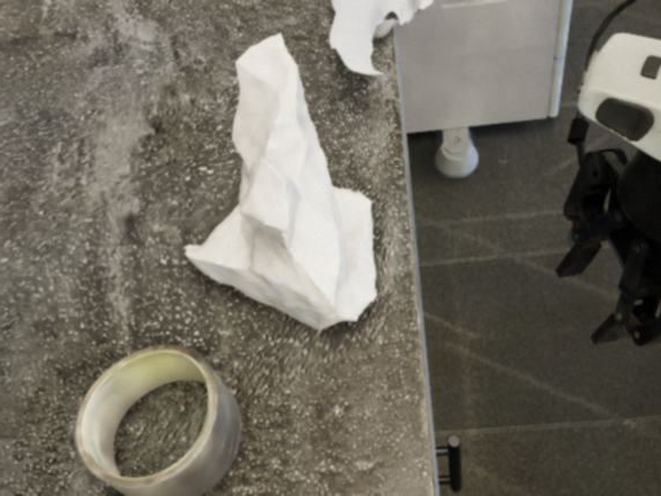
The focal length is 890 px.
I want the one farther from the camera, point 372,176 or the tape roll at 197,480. point 372,176
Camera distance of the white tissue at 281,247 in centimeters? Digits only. 52.5
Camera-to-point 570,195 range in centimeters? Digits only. 65.0
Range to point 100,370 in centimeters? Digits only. 57.7
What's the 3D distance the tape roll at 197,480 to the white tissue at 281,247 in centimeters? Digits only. 14.3
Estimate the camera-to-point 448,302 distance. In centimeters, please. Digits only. 151.8
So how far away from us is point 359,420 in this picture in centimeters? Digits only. 53.6
